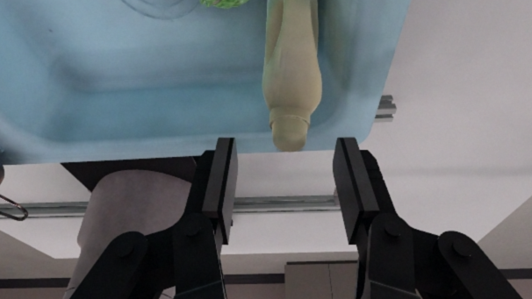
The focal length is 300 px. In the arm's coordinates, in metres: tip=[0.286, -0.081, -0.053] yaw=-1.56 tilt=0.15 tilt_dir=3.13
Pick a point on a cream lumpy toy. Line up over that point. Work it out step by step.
Cream lumpy toy: at (282, 95)
Spot straight below the gripper: (285, 144)
Gap right in the picture ~ -0.001 m
Gap up in the picture ~ 0.013 m
Picture right, in the arm's axes = (cos(yaw), sin(yaw)) = (cos(-1.56), sin(-1.56)) = (0.011, -1.000)
Picture up, in the arm's axes = (-sin(yaw), cos(yaw)) = (1.000, 0.011)
Move = gap right * picture right + gap up * picture up = -0.001 * (0.011, -1.000) + 0.013 * (1.000, 0.011) = (0.013, 0.001) m
Target = tip + move = (0.286, -0.081) + (0.013, 0.001) = (0.299, -0.080) m
Distance to move = sqrt(0.013**2 + 0.001**2) = 0.013 m
Lined up to begin with (within 0.02 m)? 0.013 < 0.02, so yes
